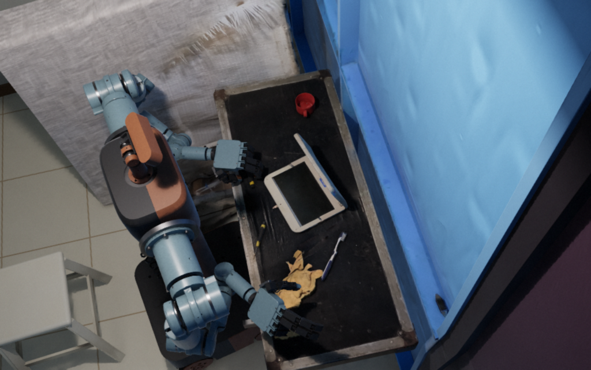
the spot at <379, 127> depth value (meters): 2.0
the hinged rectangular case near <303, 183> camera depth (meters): 2.2
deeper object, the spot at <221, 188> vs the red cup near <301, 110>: spot at <221, 188>
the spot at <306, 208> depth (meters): 2.2
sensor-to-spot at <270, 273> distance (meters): 2.1
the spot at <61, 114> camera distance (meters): 2.4
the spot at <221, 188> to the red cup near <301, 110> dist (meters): 0.9
